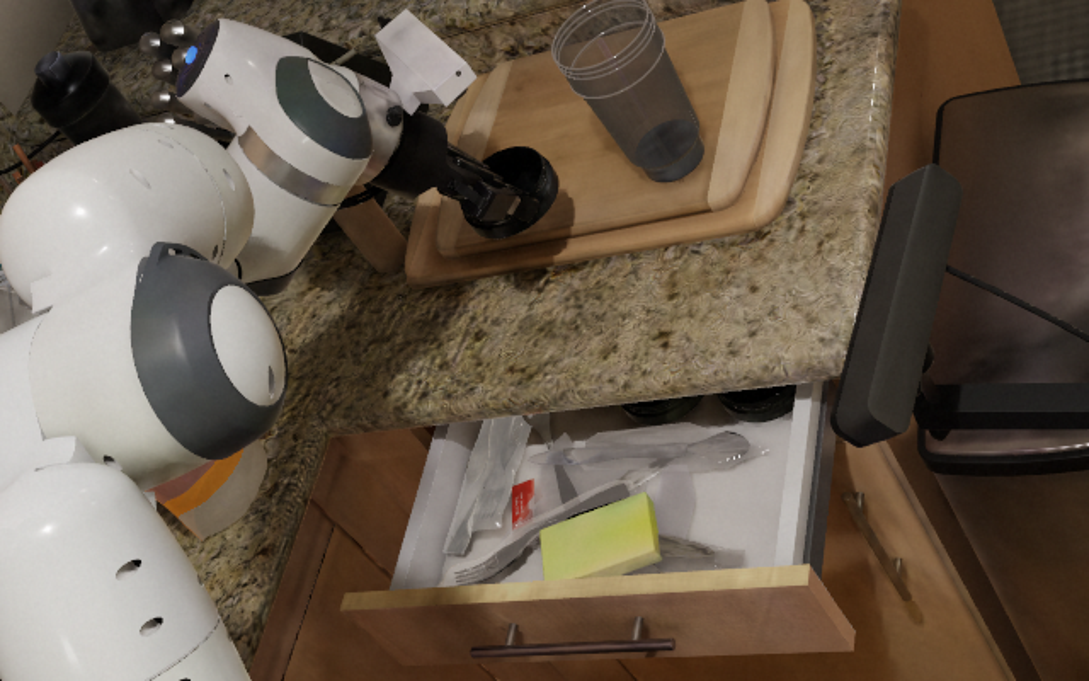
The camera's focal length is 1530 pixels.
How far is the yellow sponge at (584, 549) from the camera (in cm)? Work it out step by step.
Physical size ≈ 11.5 cm
Endpoints: (542, 565), (656, 524)
Size in pixels = √((656 − 542)² + (565 − 524)²) = 121 px
Depth = focal length × physical size / size in pixels = 1530 × 11.5 / 121 = 145.4 cm
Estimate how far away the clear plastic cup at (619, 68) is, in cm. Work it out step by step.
Physical size ≈ 18.6 cm
Endpoints: (586, 5), (678, 178)
Size in pixels = √((678 − 586)² + (178 − 5)²) = 196 px
Depth = focal length × physical size / size in pixels = 1530 × 18.6 / 196 = 145.2 cm
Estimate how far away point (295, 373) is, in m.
1.630
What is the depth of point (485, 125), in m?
1.692
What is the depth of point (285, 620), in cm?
153.1
